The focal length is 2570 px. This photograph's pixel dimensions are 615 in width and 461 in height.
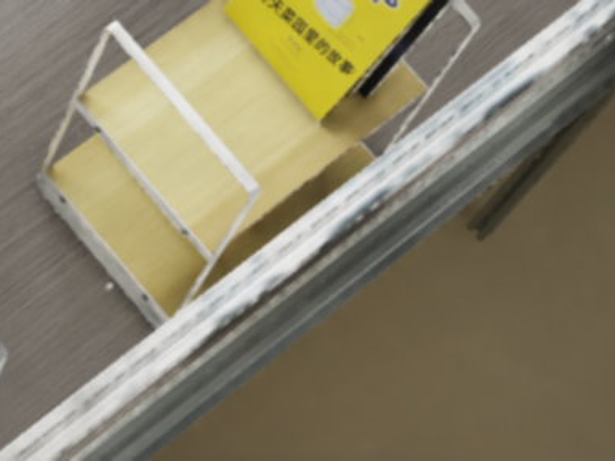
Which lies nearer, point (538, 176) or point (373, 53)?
point (373, 53)

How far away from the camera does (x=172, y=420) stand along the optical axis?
263.0cm

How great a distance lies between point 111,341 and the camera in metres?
2.570

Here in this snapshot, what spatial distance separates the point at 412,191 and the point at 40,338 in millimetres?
443

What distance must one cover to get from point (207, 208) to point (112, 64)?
321 mm

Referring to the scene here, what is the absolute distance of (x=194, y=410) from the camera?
2.673 meters

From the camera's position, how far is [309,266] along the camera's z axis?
265.4cm

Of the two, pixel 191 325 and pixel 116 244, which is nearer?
pixel 191 325

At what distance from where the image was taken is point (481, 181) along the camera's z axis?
285.5 centimetres

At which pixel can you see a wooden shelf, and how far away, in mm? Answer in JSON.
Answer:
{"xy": [266, 175], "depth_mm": 2443}

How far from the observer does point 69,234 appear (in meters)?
2.598

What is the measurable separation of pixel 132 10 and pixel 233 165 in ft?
1.584

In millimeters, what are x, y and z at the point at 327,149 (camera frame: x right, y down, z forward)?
(19, -78, 2469)

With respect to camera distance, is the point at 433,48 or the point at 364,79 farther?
the point at 433,48

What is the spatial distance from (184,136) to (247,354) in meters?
0.330

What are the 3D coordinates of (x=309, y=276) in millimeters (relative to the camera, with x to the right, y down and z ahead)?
(3, 48, 2697)

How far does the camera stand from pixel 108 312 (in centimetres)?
257.9

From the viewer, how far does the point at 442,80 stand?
277.0cm
